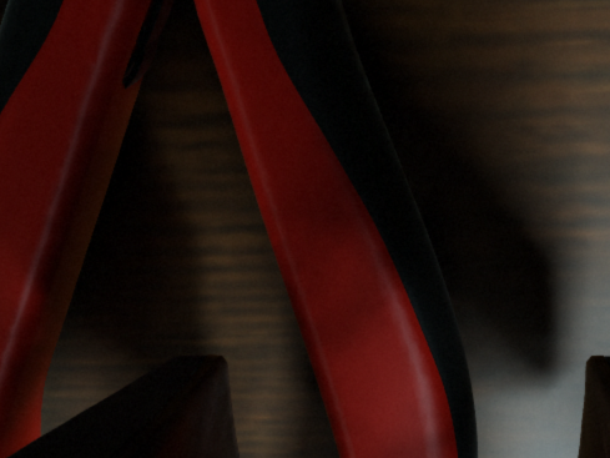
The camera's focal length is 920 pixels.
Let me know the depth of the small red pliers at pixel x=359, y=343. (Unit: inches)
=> Around 2.8 in
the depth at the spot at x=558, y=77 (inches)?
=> Around 2.9 in
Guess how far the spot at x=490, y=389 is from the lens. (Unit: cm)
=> Around 8.5 cm
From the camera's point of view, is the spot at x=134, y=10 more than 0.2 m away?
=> No
